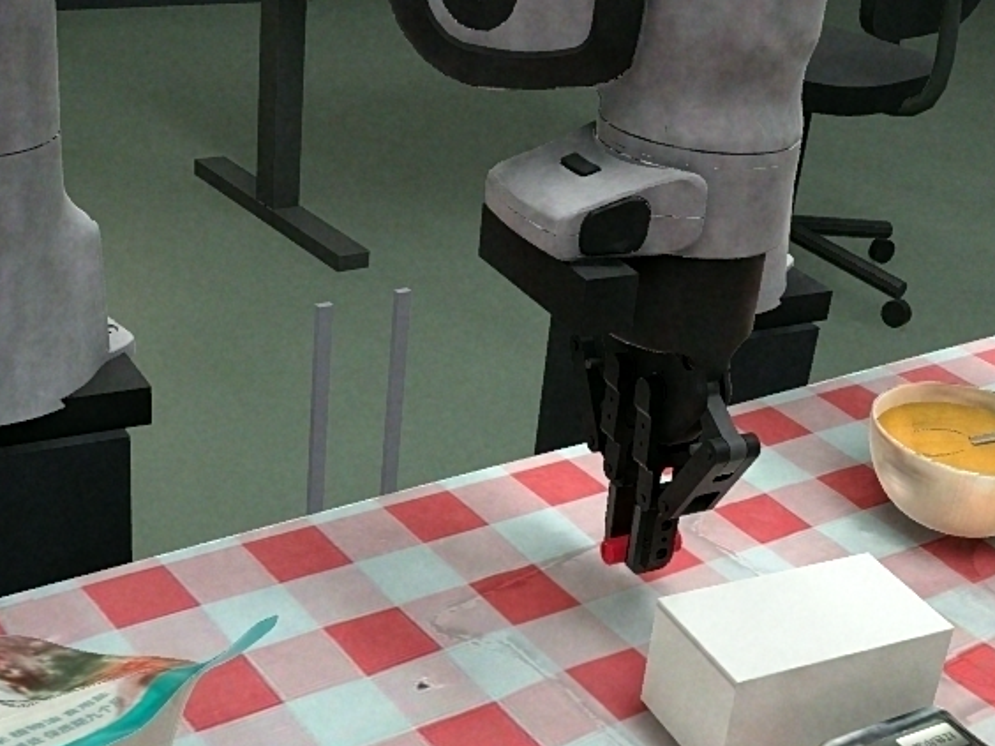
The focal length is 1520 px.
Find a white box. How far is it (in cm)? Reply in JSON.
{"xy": [722, 655], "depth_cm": 62.7}
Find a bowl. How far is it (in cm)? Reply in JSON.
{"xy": [969, 492], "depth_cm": 80.8}
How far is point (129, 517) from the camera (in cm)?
86.1
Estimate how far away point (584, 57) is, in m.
0.597
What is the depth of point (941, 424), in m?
0.878
